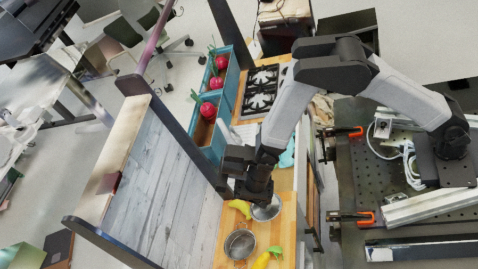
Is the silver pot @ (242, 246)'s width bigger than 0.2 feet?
Yes.
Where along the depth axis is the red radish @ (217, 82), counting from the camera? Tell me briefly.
The camera is 3.9 feet from the red radish @ (217, 82).
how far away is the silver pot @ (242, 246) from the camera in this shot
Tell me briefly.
Roughly 3.2 feet from the viewpoint.
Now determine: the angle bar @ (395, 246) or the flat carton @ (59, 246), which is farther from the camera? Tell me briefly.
The flat carton is further away.
